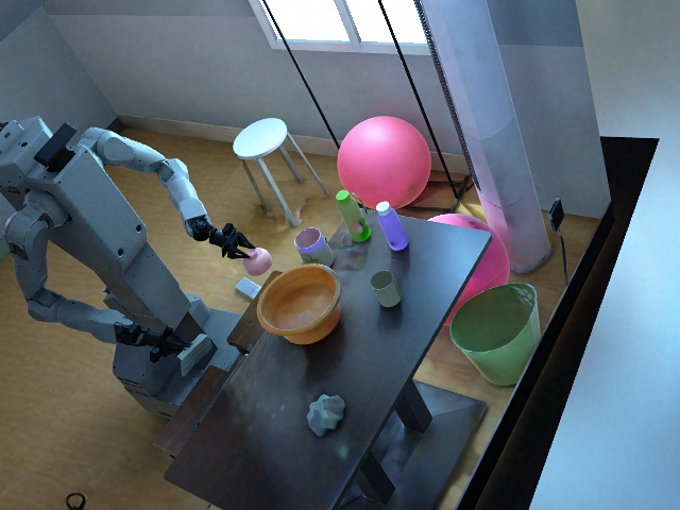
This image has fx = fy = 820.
Prompt: how far away is the green tumbler at pixel (384, 292) from the camera in this shot
Report lengths in feet.
Response: Looks like 8.6 feet.

Prompt: Check if the white stool at pixel (268, 139) is closer to camera than the cylindrical container at pixel (308, 238). Reply YES or NO.
Response: NO.

Prompt: Estimate the real-world distance between the white air conditioner at pixel (478, 120) and the green basket at pixel (503, 309). Report lengths in feet.
Response: 2.5 feet or so.

Prompt: Which one is deeper in the image, the pink ball at pixel (384, 155) or the point at (163, 309)?
Response: The pink ball at pixel (384, 155) is deeper.

Prompt: How far from the camera would you say the white air conditioner at pixel (478, 120) is (feet)?
Response: 9.9 feet from the camera.

Prompt: Give me the range from the camera to the point at (122, 281). Report lengths in feet.
Response: It's roughly 10.1 feet from the lens.

Prompt: How far does the camera sit from the green basket at pixel (503, 309) (feet)?
Response: About 10.7 feet from the camera.

Prompt: More than 3 feet between the camera and the point at (14, 10)? Reply YES or NO.
Response: YES.

